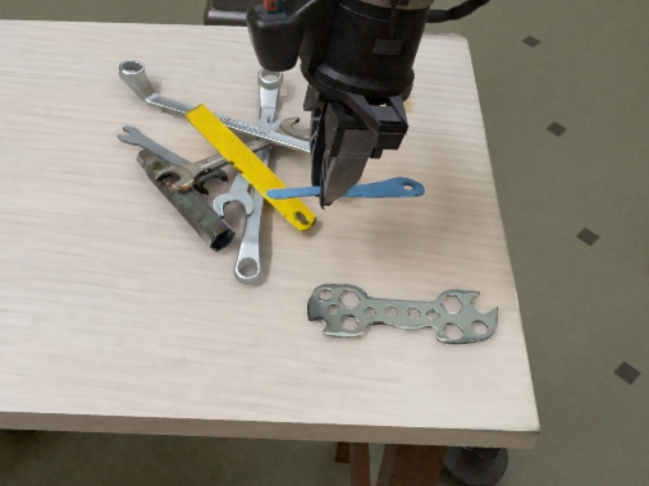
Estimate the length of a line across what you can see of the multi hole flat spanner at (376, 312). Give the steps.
Physical size: about 14.4 cm
Opposite edges: (307, 309), (497, 318)
Size in the image = sqrt((497 - 307)^2 + (318 - 309)^2) = 190 px
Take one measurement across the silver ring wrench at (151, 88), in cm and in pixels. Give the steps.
Physical size: about 7.7 cm
Opposite edges: (120, 63), (181, 114)
Size in the image = sqrt((181 - 120)^2 + (114 - 63)^2) = 80 px
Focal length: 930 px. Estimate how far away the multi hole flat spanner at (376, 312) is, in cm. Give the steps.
Distance from the camera = focal length * physical size / size in the image = 930 * 14.4 / 190 = 70.5 cm
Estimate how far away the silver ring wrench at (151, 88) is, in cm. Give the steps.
Distance from the camera = focal length * physical size / size in the image = 930 * 7.7 / 80 = 89.5 cm
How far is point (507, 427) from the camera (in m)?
0.643
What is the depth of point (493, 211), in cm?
78.1
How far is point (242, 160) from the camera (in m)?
0.783
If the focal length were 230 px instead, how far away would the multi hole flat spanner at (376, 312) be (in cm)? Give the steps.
Distance from the camera = focal length * physical size / size in the image = 230 * 14.4 / 190 = 17.4 cm
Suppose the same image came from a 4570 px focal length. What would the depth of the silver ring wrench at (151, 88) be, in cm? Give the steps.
Distance from the camera = focal length * physical size / size in the image = 4570 * 7.7 / 80 = 439.9 cm
